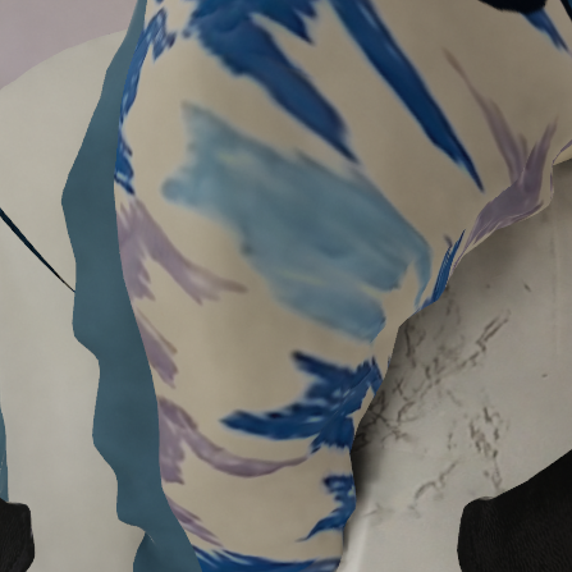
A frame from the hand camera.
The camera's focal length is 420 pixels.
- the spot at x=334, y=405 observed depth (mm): 125
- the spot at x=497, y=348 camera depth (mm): 153
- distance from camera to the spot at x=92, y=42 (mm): 229
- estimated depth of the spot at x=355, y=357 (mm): 123
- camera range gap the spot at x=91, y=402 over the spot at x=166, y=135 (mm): 128
